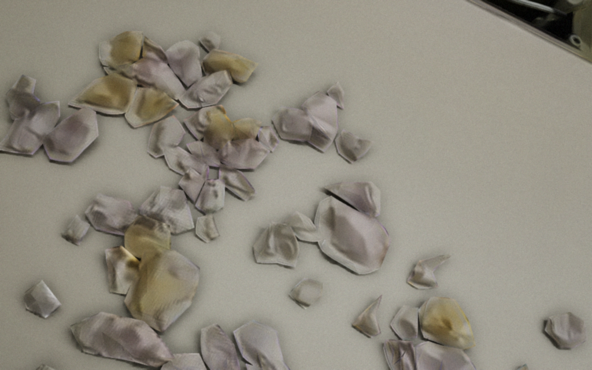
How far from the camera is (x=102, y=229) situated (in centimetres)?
26.6

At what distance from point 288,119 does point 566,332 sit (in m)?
0.250

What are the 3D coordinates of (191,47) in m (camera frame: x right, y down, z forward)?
(-0.074, -0.097, 0.319)

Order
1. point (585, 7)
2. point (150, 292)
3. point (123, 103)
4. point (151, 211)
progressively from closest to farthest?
point (150, 292)
point (151, 211)
point (123, 103)
point (585, 7)

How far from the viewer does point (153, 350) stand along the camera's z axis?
0.243 meters

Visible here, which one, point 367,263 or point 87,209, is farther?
point 367,263

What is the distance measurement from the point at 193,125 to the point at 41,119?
0.091 meters

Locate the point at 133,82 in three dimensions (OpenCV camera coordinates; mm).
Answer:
(-109, -69, 302)

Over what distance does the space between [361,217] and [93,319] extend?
0.174 m

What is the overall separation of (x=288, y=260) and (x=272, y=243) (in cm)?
1.5

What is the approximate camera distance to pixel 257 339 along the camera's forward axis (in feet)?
0.863

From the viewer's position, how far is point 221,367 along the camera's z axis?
253mm

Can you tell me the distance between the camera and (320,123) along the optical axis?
1.080 ft

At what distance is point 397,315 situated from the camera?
0.974 ft

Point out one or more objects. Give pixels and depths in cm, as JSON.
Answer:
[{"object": "yellowish-beige fragment", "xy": [446, 329], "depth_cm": 29.5}]

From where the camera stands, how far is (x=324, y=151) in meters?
0.331

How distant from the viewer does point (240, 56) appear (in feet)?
1.090

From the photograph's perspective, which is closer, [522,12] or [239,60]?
[239,60]
